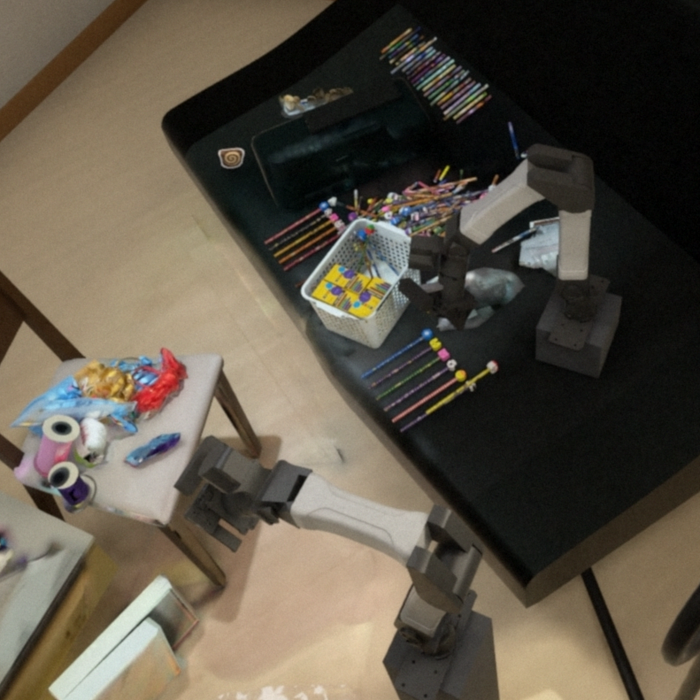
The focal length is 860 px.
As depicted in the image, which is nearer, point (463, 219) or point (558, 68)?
point (463, 219)

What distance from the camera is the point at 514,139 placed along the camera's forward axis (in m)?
2.18

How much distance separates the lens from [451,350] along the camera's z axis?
6.500 ft

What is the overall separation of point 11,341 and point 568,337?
1236mm

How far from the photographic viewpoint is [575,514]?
1.71 metres

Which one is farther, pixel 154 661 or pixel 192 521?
pixel 154 661

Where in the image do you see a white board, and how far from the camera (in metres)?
(159,596), 1.982 metres

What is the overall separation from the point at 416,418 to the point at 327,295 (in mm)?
341

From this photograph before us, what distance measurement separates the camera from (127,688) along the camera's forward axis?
1.97 metres

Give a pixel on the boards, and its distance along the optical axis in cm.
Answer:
(132, 688), 198.2 cm

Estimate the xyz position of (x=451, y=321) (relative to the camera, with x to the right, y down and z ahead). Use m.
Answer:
(0.213, -0.059, 1.794)

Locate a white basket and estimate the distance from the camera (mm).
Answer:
(373, 327), 1936 mm

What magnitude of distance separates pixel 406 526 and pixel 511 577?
28.08 inches

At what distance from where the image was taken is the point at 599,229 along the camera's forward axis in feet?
6.54

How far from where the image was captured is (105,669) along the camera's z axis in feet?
6.25

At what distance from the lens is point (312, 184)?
7.403 feet

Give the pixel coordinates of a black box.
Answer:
[341, 163]

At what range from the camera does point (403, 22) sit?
2525 millimetres

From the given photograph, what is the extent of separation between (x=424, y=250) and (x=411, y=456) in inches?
18.84

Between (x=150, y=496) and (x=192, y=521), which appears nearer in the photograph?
(x=192, y=521)

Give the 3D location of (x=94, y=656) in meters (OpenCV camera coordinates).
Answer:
(-0.556, 0.667, 1.929)
